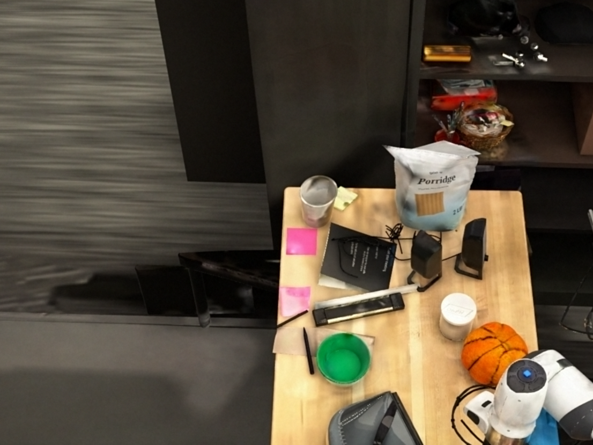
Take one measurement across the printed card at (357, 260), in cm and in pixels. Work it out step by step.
Real size ~ 17.3 cm
Edge pixels: (324, 253), (392, 268)
Size in the image = sqrt((392 - 324)**2 + (268 - 253)**2) = 70 px
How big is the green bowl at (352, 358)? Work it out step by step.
Real size ~ 12.1 cm
Edge pixels: (324, 377), (362, 339)
Size in the image = sqrt((362 - 324)**2 + (377 - 339)**2) = 54 px
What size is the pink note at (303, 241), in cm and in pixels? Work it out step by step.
Real size ~ 7.4 cm
Edge pixels: (286, 241), (316, 242)
Size in the image = sqrt((316 - 286)**2 + (242 - 241)**2) = 30 px
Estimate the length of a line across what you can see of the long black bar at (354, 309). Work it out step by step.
Real size ~ 21.3 cm
Edge pixels: (313, 318), (403, 300)
Size in the image = sqrt((403 - 313)**2 + (318 - 300)**2) = 92 px
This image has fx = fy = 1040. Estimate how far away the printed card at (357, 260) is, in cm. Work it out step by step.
Distance from the camera = focal length * real size / size in the image = 1040 * 17.3 / 70 = 257.0 cm
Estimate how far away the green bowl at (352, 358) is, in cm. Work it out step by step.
Distance from the camera = focal length * real size / size in the image = 1040 * 12.1 / 54 = 233.0 cm
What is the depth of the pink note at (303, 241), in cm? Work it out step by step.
Distance from the camera = focal length * real size / size in the image = 1040 * 7.4 / 30 = 256.5 cm
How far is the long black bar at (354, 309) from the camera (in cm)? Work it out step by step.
Distance from the camera = focal length * real size / size in the image = 1040 * 21.3 / 92 = 240.8 cm
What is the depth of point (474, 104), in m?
2.985
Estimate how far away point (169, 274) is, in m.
3.384
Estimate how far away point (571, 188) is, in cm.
329.6
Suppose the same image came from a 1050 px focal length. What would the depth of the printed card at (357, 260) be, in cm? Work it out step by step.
Distance from the camera = focal length * real size / size in the image = 1050 * 17.3 / 70 = 259.5 cm
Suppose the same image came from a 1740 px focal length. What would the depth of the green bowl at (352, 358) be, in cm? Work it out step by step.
Distance from the camera = focal length * real size / size in the image = 1740 * 12.1 / 54 = 389.9 cm
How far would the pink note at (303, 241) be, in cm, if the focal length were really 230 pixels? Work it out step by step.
Distance from the camera = focal length * real size / size in the image = 230 * 7.4 / 30 = 56.7 cm
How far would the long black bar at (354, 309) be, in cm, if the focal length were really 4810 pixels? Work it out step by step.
Distance from the camera = focal length * real size / size in the image = 4810 * 21.3 / 92 = 1113.6 cm
